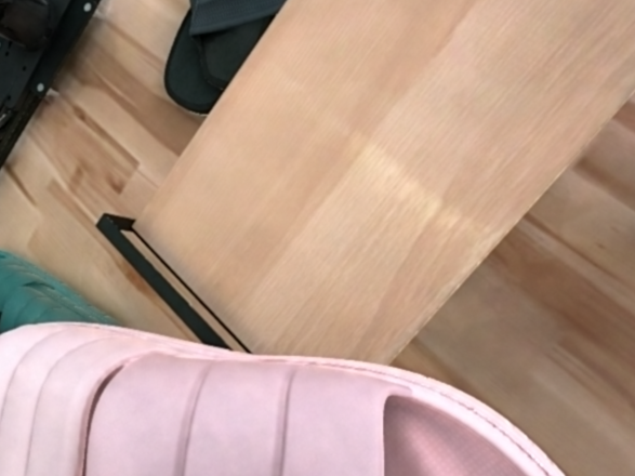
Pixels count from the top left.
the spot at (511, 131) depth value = 11.7 in.
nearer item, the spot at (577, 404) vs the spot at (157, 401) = The spot at (157, 401).
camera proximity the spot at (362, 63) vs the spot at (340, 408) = The spot at (340, 408).
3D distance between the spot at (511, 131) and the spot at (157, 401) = 9.3 in.
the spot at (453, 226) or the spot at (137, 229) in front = The spot at (453, 226).
